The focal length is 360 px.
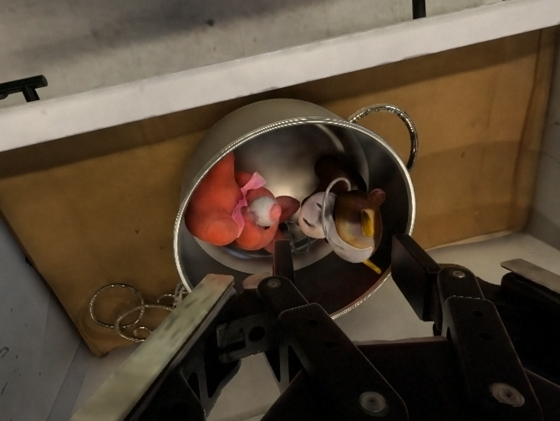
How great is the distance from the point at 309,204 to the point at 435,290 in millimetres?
84

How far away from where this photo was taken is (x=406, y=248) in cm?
14.8

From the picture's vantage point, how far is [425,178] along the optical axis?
25.5 cm

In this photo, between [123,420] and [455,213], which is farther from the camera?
[455,213]

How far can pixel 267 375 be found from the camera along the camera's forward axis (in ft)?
0.676

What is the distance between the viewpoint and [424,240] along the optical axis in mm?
276

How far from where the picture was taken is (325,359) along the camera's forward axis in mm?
79

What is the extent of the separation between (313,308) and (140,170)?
0.141 m

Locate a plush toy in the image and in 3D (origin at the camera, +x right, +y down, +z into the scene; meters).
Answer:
(346,213), at (0.034, 0.002, 0.184)

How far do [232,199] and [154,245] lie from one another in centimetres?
7.4

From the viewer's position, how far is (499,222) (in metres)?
0.268

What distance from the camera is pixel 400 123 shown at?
22.9cm

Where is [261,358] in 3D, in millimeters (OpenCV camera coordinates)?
(-11, 88, 218)

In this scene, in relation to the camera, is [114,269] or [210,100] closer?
[210,100]

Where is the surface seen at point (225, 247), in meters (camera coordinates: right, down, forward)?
(-0.035, 0.023, 0.233)

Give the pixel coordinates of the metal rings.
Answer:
(138, 295)

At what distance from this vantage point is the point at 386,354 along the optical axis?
0.090 metres

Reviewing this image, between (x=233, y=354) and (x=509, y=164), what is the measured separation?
0.239m

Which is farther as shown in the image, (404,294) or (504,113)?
(504,113)
